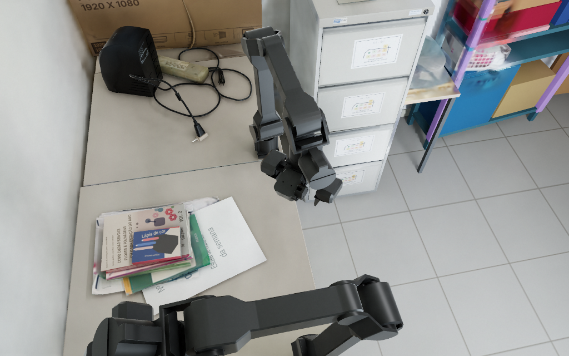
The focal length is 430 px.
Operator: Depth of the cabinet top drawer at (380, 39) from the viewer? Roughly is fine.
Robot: around 1.8 meters
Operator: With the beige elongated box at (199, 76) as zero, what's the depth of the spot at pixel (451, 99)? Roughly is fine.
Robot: around 0.9 meters
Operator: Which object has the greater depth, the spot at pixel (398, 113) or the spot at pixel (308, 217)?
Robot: the spot at pixel (308, 217)
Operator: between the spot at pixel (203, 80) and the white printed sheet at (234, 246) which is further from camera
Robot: the spot at pixel (203, 80)
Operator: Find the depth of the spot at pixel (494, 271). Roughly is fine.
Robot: around 2.5 meters
